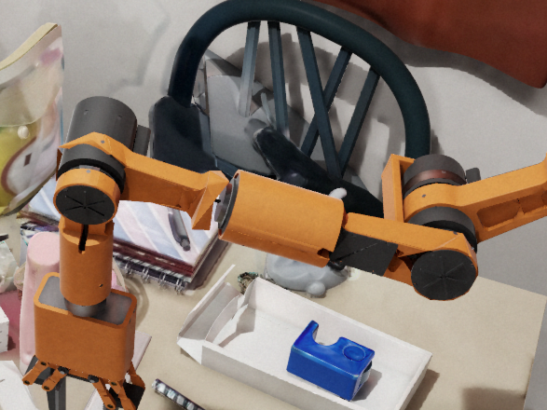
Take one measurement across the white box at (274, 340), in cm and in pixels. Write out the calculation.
Actual span ≈ 26.2 cm
Endpoints: (196, 305), (409, 400)
Span in pixels = √((409 − 196)² + (400 − 305)²) = 233 px
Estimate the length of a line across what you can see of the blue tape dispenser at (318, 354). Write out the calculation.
Actual span ≈ 8.2 cm
Endpoints: (293, 342), (361, 376)
Span in pixels = √((361 − 293)² + (376 − 342)²) = 76 px
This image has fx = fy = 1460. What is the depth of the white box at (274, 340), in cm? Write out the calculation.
Distance from the camera = focal length × actual span / span in pixels = 1460 × 26.2 / 233 = 164.2 cm
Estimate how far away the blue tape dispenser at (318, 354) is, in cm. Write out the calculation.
Distance from the camera = focal length × actual span / span in pixels = 1460 × 8.2 / 76 = 157.5 cm
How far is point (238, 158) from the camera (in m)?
1.950
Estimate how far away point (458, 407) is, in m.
1.578
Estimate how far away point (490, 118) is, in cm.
207.0
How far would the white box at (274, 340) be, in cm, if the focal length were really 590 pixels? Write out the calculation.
Distance from the camera = focal length × actual span / span in pixels = 590 × 26.2 / 233 = 66.3 cm
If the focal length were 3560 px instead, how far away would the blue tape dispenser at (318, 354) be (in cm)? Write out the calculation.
Distance from the camera = focal length × actual span / span in pixels = 3560 × 8.2 / 76 = 384.1 cm
